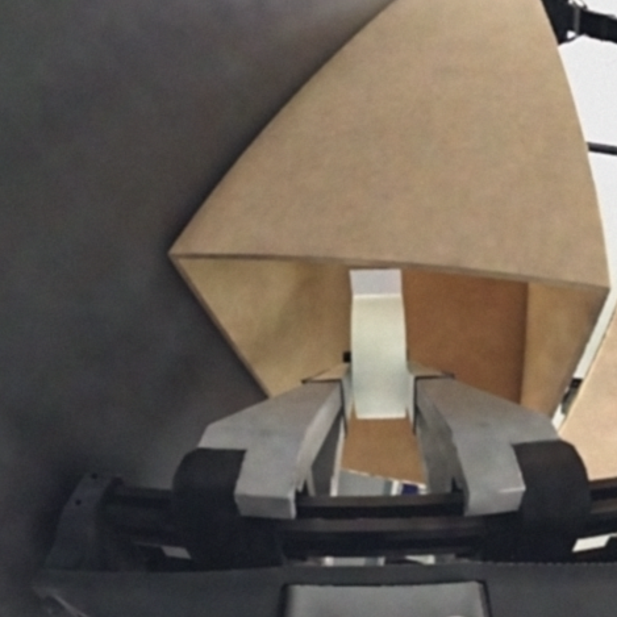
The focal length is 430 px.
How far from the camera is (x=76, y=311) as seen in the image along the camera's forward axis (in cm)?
10.2

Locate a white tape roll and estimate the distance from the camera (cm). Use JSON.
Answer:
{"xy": [382, 321], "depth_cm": 15.2}

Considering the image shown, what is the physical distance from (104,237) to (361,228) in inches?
2.70

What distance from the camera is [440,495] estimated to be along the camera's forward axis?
8.1cm

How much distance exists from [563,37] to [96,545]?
2.424ft

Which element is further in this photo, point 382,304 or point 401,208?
point 382,304

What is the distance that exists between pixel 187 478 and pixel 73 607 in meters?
0.037

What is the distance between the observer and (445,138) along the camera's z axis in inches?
5.13

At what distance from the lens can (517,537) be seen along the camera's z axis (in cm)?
6.8

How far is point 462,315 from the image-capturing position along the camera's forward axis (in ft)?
0.994

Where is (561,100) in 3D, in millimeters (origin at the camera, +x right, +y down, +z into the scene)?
(93, -85, 135)

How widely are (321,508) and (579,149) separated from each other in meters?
0.128

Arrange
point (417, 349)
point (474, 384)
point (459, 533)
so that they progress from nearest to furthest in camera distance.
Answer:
point (459, 533) < point (474, 384) < point (417, 349)

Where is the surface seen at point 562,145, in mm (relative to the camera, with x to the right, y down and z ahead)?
(78, -55, 115)

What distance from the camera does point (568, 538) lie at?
0.067 meters

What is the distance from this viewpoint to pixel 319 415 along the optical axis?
10.4 centimetres

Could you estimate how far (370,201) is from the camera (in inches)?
4.59

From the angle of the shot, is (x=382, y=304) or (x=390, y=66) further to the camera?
(x=390, y=66)
